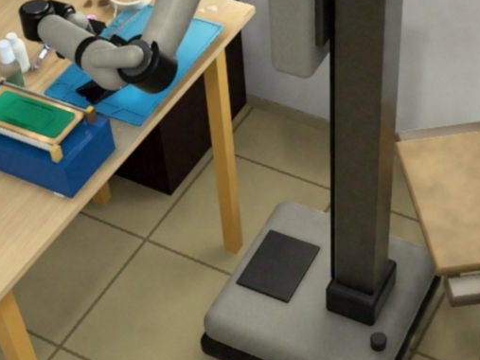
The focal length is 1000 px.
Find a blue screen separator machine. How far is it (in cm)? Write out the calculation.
Position in the image: (23, 122)
Edge pixels: (17, 177), (49, 96)
Span in pixels = sqrt((49 - 17)^2 + (177 - 96)^2) = 87 px
Real span ≈ 17.0 cm
Distance = focal length * real span / span in pixels = 1000 * 17.0 / 87 = 195.4 cm
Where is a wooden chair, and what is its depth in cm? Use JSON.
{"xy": [450, 176], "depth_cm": 230.2}
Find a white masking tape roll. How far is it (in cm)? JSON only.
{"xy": [139, 3], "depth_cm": 232.2}
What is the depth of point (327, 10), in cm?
188.5
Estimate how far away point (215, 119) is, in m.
2.53
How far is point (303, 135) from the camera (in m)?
3.22
